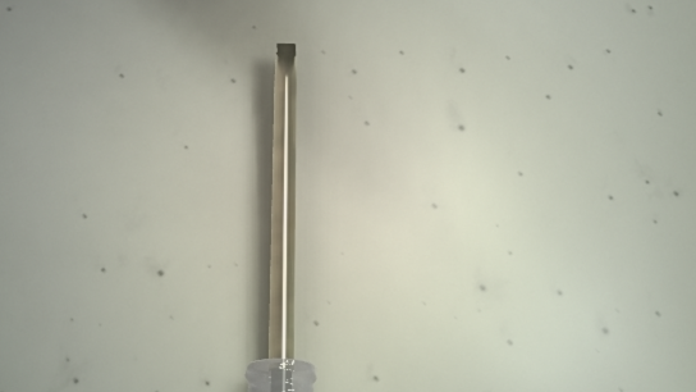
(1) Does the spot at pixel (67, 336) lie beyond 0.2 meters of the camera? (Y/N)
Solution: N
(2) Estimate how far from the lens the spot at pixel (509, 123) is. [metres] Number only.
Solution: 0.198
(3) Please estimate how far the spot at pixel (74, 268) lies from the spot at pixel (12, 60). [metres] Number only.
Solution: 0.052
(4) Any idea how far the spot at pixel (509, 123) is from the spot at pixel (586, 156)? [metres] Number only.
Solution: 0.018
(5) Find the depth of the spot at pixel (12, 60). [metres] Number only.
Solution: 0.192
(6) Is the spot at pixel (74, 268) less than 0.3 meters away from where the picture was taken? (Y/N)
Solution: Y
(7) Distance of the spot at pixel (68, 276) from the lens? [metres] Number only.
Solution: 0.174
